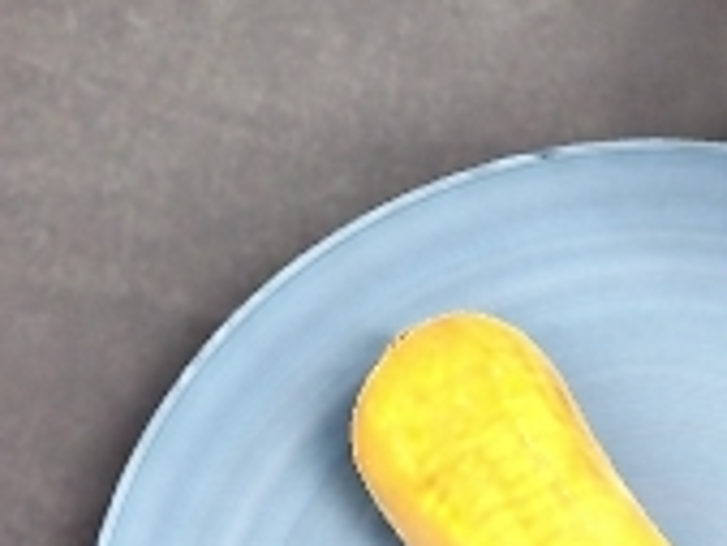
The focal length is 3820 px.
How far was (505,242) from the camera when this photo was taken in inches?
28.78

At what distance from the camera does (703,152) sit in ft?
2.354

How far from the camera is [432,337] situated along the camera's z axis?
0.692 meters

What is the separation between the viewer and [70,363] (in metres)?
0.750

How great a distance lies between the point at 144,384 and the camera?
74.5 cm

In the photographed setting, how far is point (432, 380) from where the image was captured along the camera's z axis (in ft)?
2.251

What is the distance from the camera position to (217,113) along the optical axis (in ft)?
2.531

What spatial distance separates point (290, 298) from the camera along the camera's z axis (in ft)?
2.367

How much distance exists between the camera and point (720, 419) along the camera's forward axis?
71.6cm
